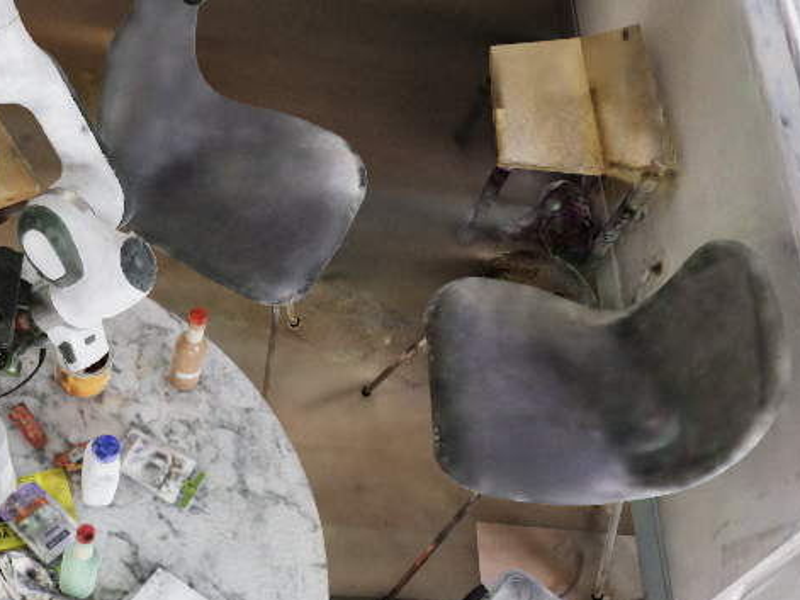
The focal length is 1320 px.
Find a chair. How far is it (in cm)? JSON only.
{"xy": [544, 371], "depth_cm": 254.9}
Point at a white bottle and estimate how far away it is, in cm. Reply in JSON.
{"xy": [99, 481], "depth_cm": 181.5}
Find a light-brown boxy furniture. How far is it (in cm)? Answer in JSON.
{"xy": [588, 84], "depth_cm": 315.0}
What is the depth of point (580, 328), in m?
2.61
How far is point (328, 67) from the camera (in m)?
3.49
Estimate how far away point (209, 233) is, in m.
2.57
